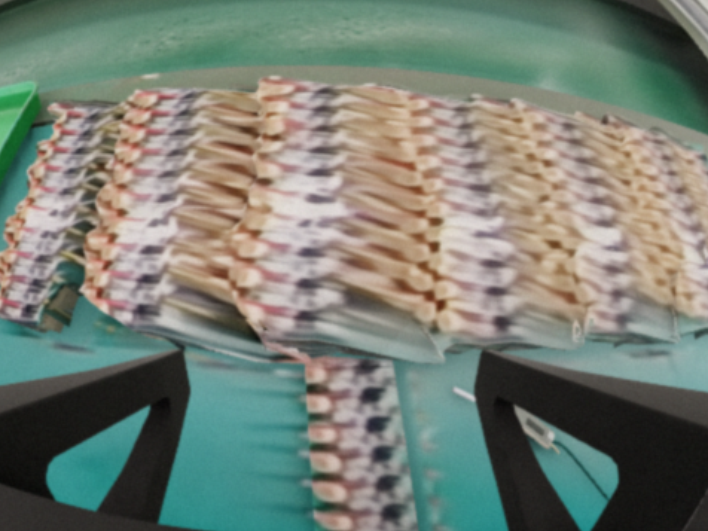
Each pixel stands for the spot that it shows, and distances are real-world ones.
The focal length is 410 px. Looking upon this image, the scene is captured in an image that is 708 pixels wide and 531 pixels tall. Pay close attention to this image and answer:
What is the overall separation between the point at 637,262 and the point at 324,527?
0.239m

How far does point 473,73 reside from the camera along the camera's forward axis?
349 mm

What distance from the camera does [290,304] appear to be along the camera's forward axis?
0.611 ft

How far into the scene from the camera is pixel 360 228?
0.210 metres

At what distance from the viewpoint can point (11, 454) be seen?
37 mm

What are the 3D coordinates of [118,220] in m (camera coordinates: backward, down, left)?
(-0.201, -0.026, 0.130)

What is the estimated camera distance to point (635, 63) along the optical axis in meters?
0.407

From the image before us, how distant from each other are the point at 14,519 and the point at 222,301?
17.6cm

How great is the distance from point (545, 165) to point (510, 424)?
0.200m

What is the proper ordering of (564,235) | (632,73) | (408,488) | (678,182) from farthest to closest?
(632,73), (678,182), (564,235), (408,488)

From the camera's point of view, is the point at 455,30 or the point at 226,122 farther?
the point at 455,30

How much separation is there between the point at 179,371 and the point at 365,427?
12.2cm

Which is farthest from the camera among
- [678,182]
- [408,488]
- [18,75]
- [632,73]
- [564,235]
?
[632,73]

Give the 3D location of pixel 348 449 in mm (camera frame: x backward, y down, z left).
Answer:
(-190, 91, 2)

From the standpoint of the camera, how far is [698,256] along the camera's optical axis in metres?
0.229

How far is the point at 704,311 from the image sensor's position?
204 millimetres

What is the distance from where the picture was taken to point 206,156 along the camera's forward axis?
0.219 m

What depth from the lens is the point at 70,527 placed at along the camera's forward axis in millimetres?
23

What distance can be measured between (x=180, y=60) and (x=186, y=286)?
27.2 cm

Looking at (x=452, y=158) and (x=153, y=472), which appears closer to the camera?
(x=153, y=472)

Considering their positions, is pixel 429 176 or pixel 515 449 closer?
pixel 515 449

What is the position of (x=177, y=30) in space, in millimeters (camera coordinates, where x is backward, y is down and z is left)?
(-364, -255, 185)

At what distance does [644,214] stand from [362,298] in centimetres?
20.8
